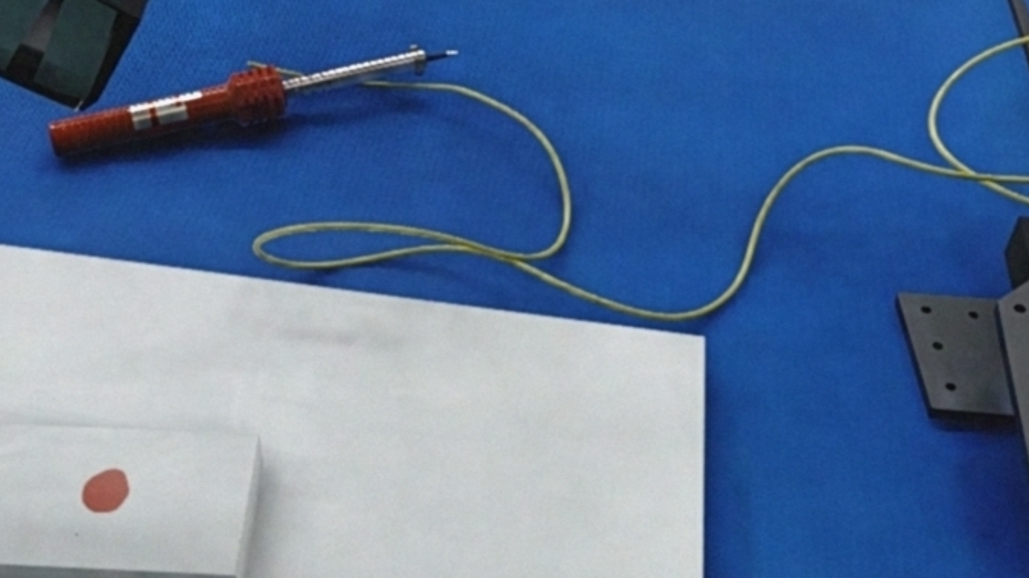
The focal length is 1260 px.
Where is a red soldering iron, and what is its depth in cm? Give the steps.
Position in the image: (162, 117)
Opposite edges: (50, 139), (456, 53)
Apparent size = √((456 - 50)² + (139 - 53)²) = 415 px
True size ≈ 20.0 cm
Depth = focal length · true size / apparent size = 1260 · 20.0 / 415 = 60.7 cm
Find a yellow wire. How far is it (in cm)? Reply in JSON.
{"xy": [956, 165], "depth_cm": 53.1}
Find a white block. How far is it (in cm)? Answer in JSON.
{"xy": [174, 501], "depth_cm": 41.1}
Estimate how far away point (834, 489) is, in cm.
44.2
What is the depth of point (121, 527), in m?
0.40
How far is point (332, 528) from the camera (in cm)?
42.0
